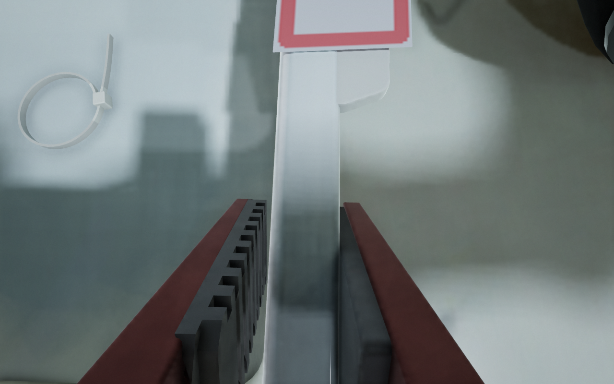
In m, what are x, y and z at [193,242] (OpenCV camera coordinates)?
(-0.047, 0.021, 0.129)

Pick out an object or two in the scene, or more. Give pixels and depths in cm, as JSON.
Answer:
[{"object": "white cable tie", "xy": [101, 105], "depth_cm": 13.8}]

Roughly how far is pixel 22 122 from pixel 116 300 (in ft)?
0.298

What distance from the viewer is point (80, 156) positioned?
0.454 feet

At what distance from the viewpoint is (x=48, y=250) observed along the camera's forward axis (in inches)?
5.08

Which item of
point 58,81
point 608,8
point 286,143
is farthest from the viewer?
point 58,81

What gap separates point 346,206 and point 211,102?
104 mm

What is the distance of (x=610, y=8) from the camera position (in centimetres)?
11.7

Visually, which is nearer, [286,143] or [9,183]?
[286,143]

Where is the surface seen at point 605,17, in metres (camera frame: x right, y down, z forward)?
(0.115, -0.068, 0.120)

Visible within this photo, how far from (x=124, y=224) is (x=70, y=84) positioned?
0.246 ft

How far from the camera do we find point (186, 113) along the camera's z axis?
0.143 meters

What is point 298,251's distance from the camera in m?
0.048

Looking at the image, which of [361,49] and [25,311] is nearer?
[361,49]

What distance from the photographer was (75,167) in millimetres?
137

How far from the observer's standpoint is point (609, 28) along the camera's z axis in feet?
0.357

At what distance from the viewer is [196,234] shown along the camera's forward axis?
130 millimetres

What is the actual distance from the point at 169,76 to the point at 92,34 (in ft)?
0.153
